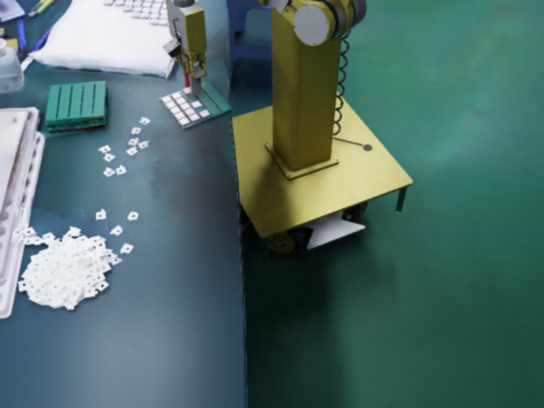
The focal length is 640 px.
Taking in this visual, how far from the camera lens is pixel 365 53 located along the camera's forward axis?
2.805 m

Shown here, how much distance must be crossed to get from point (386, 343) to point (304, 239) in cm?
39.3

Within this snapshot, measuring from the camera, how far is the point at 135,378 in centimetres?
96.8

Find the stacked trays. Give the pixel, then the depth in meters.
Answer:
(38, 144), 1.293 meters

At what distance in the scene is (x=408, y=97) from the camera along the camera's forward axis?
260.6cm

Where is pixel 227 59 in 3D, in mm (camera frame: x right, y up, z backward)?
(-105, 340, -1503)

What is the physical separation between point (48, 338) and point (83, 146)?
444 millimetres

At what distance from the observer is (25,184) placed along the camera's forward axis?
1.215 m

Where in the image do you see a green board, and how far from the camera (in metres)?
(99,92), 1.371 metres

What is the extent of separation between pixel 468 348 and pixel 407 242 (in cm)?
40.7

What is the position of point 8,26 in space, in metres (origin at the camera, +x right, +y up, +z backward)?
(-0.662, 0.444, -1.598)

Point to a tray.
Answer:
(25,160)

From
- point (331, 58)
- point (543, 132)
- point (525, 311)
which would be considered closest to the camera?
point (331, 58)

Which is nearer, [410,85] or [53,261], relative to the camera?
[53,261]

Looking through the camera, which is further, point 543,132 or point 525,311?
point 543,132

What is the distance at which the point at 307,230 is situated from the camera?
2.142 metres

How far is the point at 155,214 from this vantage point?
1.185 m

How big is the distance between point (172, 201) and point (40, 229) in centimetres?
24.4

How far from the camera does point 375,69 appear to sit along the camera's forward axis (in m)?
2.732

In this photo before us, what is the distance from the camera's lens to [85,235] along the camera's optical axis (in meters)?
1.151
